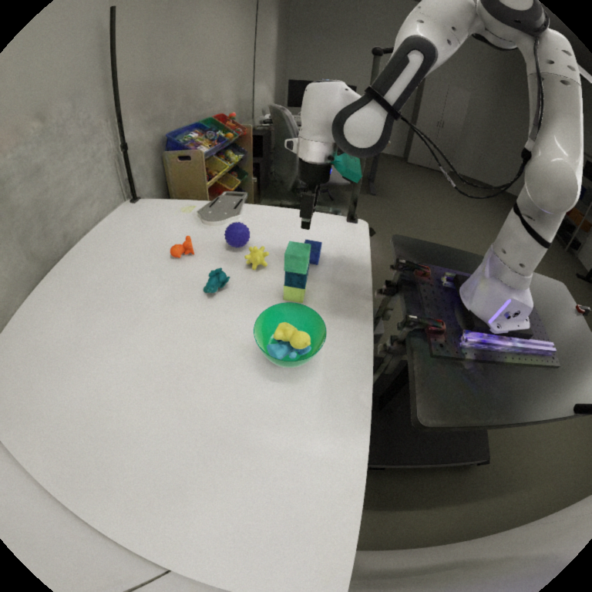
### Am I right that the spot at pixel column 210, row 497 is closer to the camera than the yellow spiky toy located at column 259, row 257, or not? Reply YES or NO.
YES

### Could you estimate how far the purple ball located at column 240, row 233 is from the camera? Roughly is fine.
80 cm

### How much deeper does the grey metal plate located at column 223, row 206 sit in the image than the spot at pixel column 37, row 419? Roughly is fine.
64 cm

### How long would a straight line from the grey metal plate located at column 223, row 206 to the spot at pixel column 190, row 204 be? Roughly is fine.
19 cm

